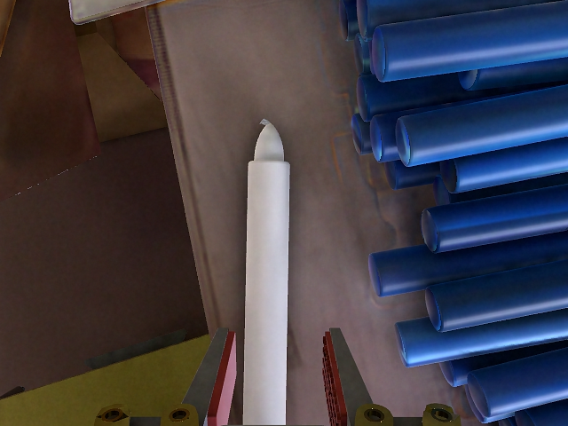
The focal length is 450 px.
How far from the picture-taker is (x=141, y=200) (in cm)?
100.1

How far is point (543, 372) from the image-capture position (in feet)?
0.72

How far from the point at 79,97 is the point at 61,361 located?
28.25 inches

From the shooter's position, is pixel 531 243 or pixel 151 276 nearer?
pixel 531 243

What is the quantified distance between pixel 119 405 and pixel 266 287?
0.365 feet

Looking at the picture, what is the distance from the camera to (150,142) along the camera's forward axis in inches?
39.60

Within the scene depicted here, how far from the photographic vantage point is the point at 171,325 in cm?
99.1

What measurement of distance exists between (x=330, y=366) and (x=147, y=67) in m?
0.61

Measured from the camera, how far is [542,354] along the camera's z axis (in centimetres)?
23.1

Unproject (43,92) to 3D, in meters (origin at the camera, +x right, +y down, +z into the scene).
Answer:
(-0.258, -0.129, 0.481)

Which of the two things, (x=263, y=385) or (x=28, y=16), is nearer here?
(x=263, y=385)

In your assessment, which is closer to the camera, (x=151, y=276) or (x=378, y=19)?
(x=378, y=19)

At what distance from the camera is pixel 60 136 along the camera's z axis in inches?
19.25

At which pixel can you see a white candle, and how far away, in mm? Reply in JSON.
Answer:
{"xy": [270, 261], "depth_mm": 238}

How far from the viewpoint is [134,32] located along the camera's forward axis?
0.61 m

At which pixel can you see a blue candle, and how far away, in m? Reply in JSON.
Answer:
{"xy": [425, 56], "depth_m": 0.180}

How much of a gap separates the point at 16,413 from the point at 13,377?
336mm

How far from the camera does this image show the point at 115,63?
25.09 inches

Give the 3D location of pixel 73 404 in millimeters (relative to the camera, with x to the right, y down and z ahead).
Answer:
(-331, 300, 702)
